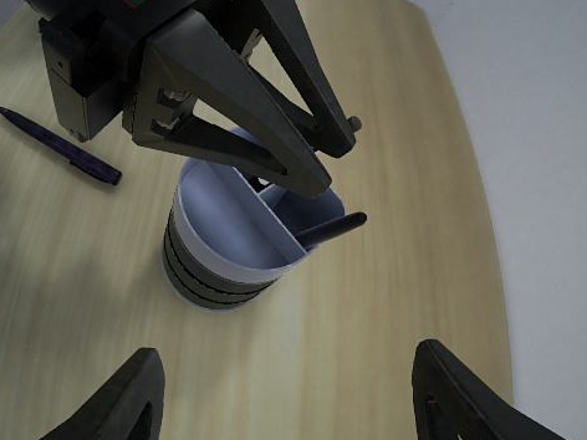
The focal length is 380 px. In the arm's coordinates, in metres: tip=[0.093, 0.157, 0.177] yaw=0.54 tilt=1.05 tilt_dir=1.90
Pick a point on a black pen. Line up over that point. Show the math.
Black pen: at (328, 229)
Where the gripper would land: (196, 377)
Offset right in the picture ≈ 0.034 m
Offset up in the picture ≈ 0.060 m
Picture right, in the arm's axes = (cos(yaw), sin(yaw)) = (cos(0.54), sin(0.54)) = (0.858, 0.514)
Picture up, in the arm's axes = (-sin(yaw), cos(yaw)) = (-0.514, 0.858)
Move = offset right × picture right + offset up × picture up = 0.034 × (0.858, 0.514) + 0.060 × (-0.514, 0.858) = (-0.002, 0.069) m
New position = tip + move = (0.093, 0.157) + (-0.002, 0.069) = (0.091, 0.226) m
Length of the move = √((-0.002)² + 0.069²) = 0.069 m
Lined up before the move (within 0.02 m)? 0.069 ≥ 0.02, so no
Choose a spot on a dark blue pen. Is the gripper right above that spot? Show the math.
Dark blue pen: at (115, 179)
Where the gripper would land: (196, 377)
Offset right in the picture ≈ -0.074 m
Offset up in the picture ≈ 0.134 m
Picture right, in the arm's axes = (cos(yaw), sin(yaw)) = (cos(0.54), sin(0.54)) = (0.858, 0.514)
Picture up, in the arm's axes = (-sin(yaw), cos(yaw)) = (-0.514, 0.858)
Move = offset right × picture right + offset up × picture up = -0.074 × (0.858, 0.514) + 0.134 × (-0.514, 0.858) = (-0.132, 0.077) m
New position = tip + move = (0.093, 0.157) + (-0.132, 0.077) = (-0.039, 0.234) m
Length of the move = √((-0.132)² + 0.077²) = 0.153 m
Lined up (within 0.02 m)? 0.153 ≥ 0.02, so no
